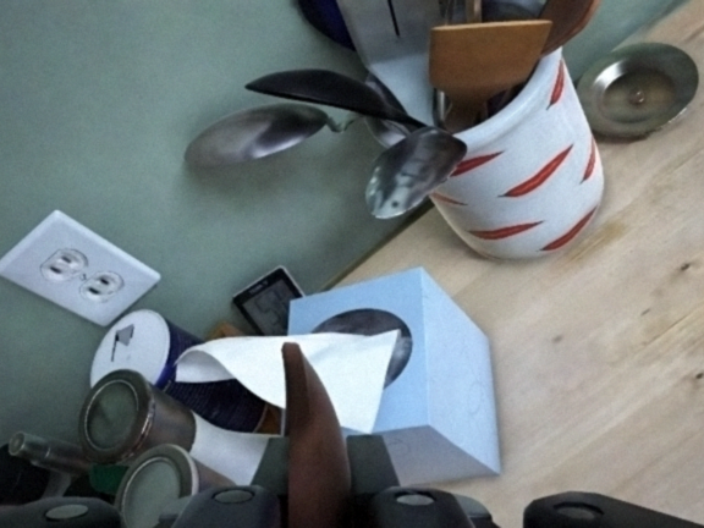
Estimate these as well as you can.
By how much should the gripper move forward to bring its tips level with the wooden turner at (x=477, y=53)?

243 mm

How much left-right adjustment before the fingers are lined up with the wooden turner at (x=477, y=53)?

81 mm right

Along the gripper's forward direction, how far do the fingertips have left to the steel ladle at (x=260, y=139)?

320 mm

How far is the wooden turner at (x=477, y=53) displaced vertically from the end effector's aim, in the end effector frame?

163 mm up

